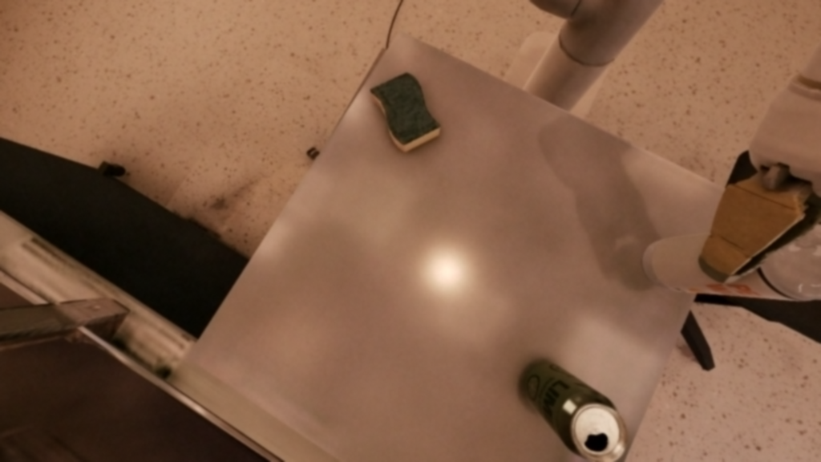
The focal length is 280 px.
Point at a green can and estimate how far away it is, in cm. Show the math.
Pixel: (571, 409)
Endpoints: (554, 432), (596, 390)
Span in pixels = √((596 − 554)² + (432 − 390)²) = 59 px
Real span ≈ 6.2 cm
Depth = focal length × real span ÷ span in pixels = 280 × 6.2 ÷ 59 = 29.4 cm
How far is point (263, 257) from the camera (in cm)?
42.7
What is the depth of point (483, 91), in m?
0.456
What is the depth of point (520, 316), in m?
0.402
